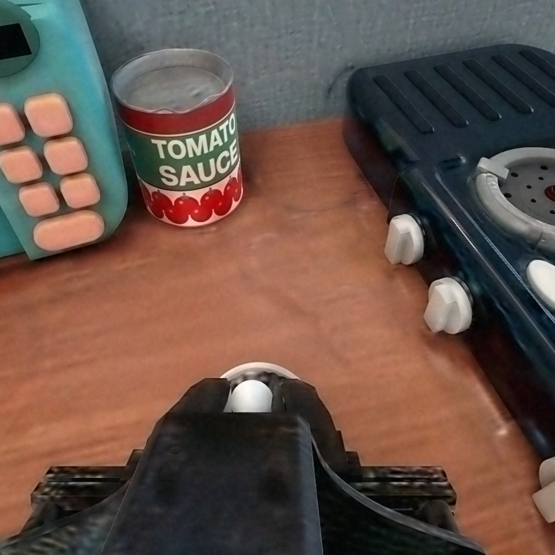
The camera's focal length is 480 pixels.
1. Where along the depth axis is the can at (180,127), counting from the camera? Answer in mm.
251
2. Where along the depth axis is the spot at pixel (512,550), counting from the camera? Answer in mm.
191
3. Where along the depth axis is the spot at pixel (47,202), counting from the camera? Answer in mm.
254
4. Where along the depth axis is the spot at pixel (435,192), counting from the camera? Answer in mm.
261
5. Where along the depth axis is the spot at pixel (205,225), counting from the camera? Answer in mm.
307
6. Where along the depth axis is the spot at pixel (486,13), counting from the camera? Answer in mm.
367
